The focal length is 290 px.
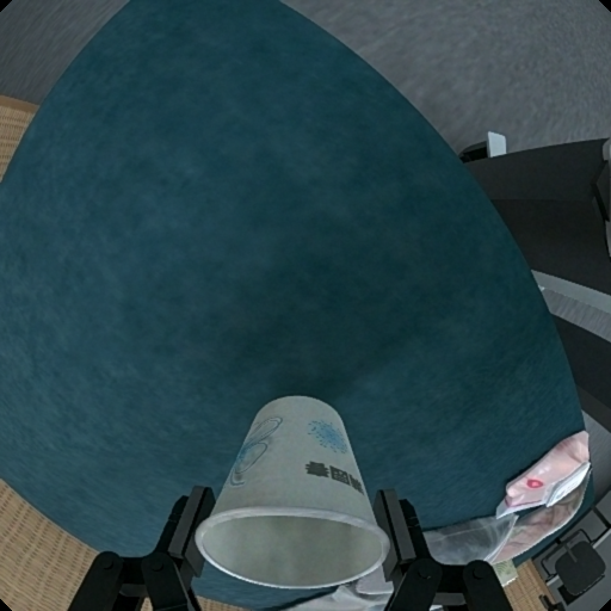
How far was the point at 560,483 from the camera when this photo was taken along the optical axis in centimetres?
21.7

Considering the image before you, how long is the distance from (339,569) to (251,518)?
0.165ft

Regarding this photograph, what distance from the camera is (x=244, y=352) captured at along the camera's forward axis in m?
0.183

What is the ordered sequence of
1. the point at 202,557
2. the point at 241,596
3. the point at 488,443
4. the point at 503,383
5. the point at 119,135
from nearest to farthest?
1. the point at 202,557
2. the point at 119,135
3. the point at 503,383
4. the point at 488,443
5. the point at 241,596

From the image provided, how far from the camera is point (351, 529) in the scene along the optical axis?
107mm

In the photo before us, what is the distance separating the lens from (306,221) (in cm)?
16.3

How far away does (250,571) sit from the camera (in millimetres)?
91

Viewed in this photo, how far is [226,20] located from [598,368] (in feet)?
2.762

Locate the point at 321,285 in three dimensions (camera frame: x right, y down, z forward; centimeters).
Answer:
(1.0, -1.2, 17.4)

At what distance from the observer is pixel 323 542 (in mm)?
109

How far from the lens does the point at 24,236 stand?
0.476 ft

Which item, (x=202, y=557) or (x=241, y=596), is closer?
(x=202, y=557)

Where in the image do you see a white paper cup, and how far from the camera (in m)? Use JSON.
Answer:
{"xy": [306, 529], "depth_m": 0.119}

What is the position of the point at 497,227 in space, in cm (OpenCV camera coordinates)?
(13.6, -5.5, 17.1)

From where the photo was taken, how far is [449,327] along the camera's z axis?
0.190 metres

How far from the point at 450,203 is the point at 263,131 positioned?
124mm

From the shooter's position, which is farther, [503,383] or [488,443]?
[488,443]

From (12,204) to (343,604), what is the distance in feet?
2.201
